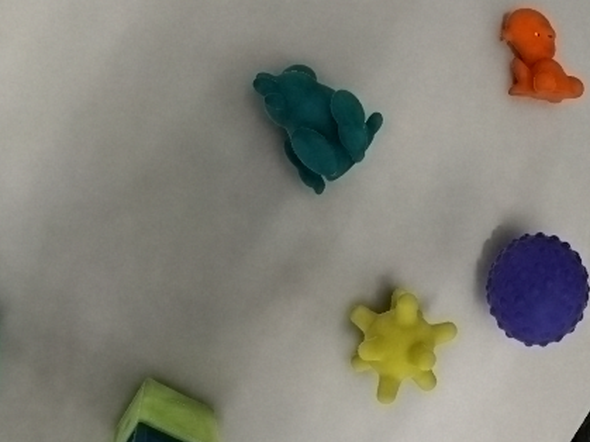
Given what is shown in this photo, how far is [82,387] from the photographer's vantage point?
22.4cm

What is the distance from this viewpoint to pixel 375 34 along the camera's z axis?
25.9 centimetres

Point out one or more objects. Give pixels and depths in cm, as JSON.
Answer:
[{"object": "purple ball", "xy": [548, 310], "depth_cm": 22.8}, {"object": "orange toy", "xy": [530, 41], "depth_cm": 26.8}]

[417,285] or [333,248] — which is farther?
[417,285]

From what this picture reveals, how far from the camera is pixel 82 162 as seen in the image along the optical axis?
0.704 feet

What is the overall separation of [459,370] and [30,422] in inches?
13.74

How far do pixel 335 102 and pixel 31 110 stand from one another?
0.183 metres

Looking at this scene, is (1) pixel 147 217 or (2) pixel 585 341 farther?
(2) pixel 585 341

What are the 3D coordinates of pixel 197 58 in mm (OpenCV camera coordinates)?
(-57, -103, 229)

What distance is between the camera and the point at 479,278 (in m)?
0.300

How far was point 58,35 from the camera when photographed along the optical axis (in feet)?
0.665

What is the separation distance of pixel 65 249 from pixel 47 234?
0.016 metres

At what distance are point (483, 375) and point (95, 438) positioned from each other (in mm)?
330

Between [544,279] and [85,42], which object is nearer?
[85,42]

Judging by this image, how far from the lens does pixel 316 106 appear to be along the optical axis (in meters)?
0.208

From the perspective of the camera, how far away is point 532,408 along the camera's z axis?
34.6cm

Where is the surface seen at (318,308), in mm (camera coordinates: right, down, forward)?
(17, 59, 264)

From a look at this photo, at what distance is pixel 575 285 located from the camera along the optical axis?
22.6 centimetres
